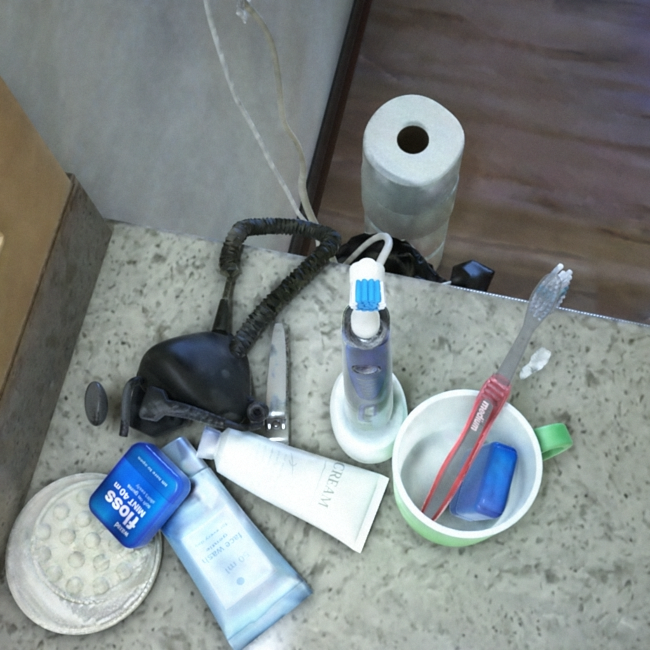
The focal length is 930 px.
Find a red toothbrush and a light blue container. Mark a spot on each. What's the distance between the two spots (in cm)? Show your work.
Red toothbrush: pixel (466, 441), depth ≈ 49.6 cm
Light blue container: pixel (253, 588), depth ≈ 52.8 cm
Difference across the image ≈ 14.6 cm
Depth difference = 52.8 - 49.6 = 3.2 cm
Total distance = sqrt(difference across the image^2 + depth difference^2) = sqrt(14.6^2 + 3.2^2) = 14.9 cm
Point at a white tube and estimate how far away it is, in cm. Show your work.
Pixel: (338, 511)
Opposite edges: (214, 453), (374, 515)
Span in the image = sqrt((374 - 214)^2 + (515 - 453)^2) = 172 px
Actual span ≈ 10.1 cm
Distance = focal length * actual span / span in the image = 930 * 10.1 / 172 = 54.6 cm
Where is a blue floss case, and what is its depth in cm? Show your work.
Pixel: (127, 488)
Opposite edges: (109, 531), (168, 458)
Span in the image = sqrt((168 - 109)^2 + (531 - 458)^2) = 94 px
Actual span ≈ 5.2 cm
Distance = focal length * actual span / span in the image = 930 * 5.2 / 94 = 51.4 cm
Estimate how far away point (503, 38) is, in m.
1.642
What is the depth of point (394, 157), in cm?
118.5
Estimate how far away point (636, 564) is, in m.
0.534
